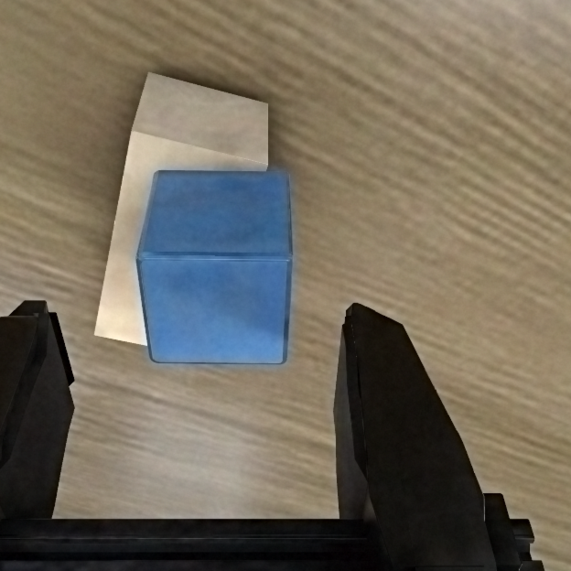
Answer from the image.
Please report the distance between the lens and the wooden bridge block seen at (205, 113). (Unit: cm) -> 16.1
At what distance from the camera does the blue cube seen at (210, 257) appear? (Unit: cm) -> 13.2
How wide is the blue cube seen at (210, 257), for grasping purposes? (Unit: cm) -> 2.9
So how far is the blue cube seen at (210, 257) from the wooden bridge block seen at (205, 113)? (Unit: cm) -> 4.5
